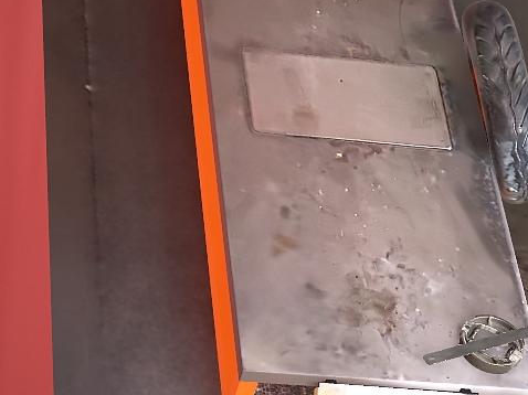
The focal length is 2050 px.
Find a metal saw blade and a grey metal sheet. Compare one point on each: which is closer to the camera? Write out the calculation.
Metal saw blade: pixel (490, 341), depth ≈ 356.6 cm
Grey metal sheet: pixel (356, 111), depth ≈ 393.0 cm
Depths: 356.6 < 393.0
Closer: metal saw blade
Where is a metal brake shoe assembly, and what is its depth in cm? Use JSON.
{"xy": [483, 358], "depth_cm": 354.8}
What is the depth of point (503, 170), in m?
3.914
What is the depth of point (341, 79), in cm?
398.6
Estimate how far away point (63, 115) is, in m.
3.987
